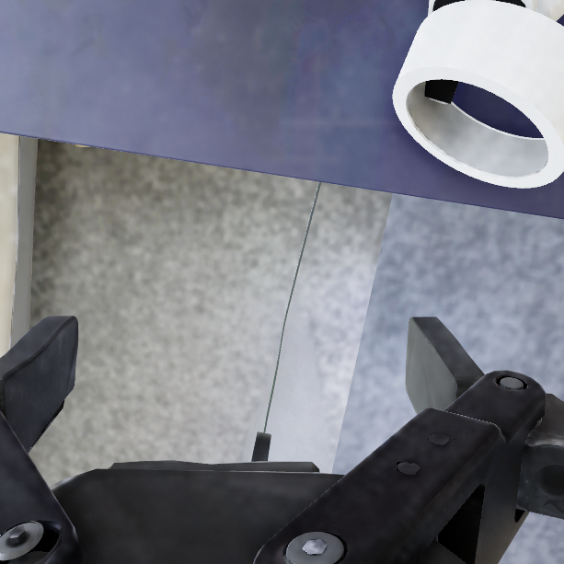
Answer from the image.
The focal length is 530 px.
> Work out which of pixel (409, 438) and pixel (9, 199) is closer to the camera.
pixel (409, 438)
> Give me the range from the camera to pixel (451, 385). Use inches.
4.0
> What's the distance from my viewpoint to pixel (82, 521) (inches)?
2.5
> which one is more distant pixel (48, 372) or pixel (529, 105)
pixel (529, 105)
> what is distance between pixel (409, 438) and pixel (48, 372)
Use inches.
3.4
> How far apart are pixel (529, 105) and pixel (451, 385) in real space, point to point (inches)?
5.6
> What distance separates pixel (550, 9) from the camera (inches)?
9.2
